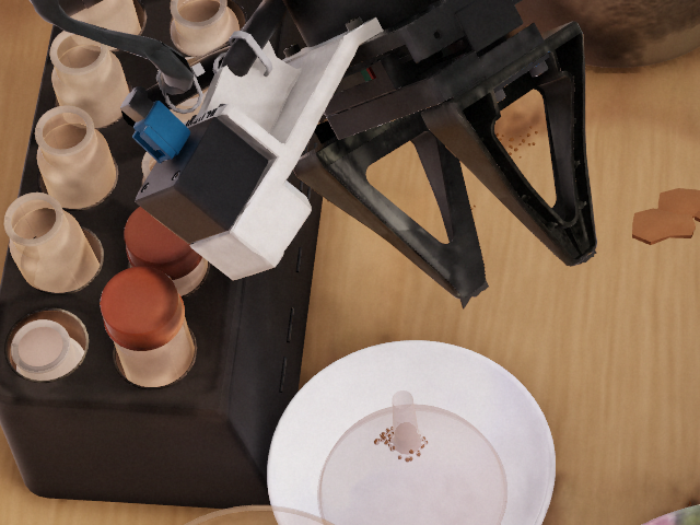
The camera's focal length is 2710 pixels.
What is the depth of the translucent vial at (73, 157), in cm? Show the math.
Real size ≈ 4.3 cm
Edge pixels: (57, 107), (89, 205)
Size in pixels = √((89 − 57)² + (205 − 107)²) = 103 px
Distance from the camera = focal length × real size / size in pixels = 2710 × 4.3 / 103 = 113.1 cm
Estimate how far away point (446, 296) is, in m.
1.155
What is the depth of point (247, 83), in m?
0.896
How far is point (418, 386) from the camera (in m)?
1.109
